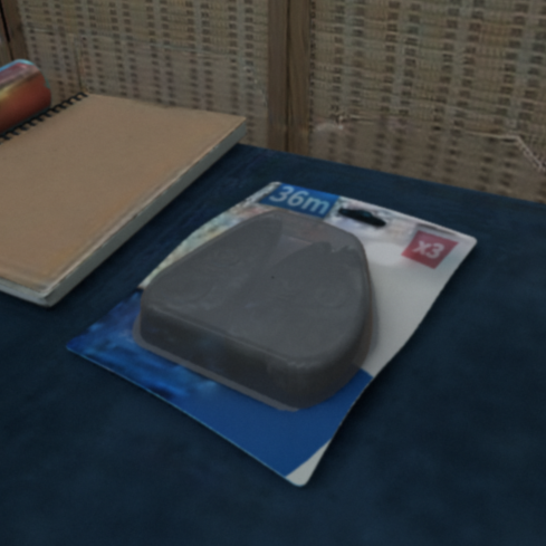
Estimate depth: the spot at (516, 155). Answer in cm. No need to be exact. Roughly 70 centimeters from the viewpoint.
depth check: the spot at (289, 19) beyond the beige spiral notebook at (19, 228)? yes
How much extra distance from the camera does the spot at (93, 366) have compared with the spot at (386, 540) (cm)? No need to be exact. About 6 centimeters.
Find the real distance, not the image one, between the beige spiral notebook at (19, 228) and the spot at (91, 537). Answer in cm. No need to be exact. Close to 18 centimeters.
